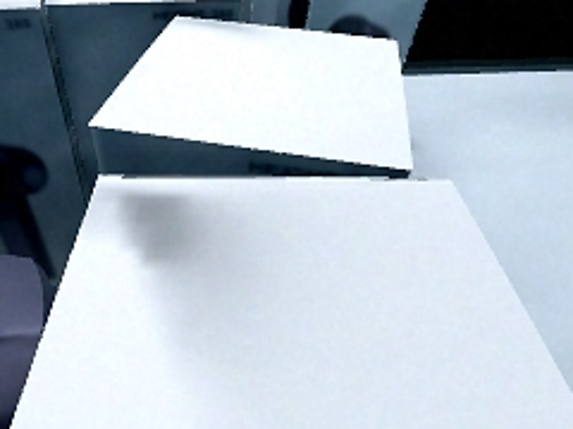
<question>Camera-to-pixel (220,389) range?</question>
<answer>5.4 centimeters.</answer>
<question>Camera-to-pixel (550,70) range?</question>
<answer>59.7 centimeters.</answer>
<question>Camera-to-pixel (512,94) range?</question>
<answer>53.6 centimeters.</answer>
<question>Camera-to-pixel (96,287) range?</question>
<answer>6.1 centimeters.</answer>
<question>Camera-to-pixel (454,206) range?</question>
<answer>8.7 centimeters.</answer>
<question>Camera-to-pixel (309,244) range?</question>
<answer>7.4 centimeters.</answer>
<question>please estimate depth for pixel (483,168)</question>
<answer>42.3 centimeters.</answer>
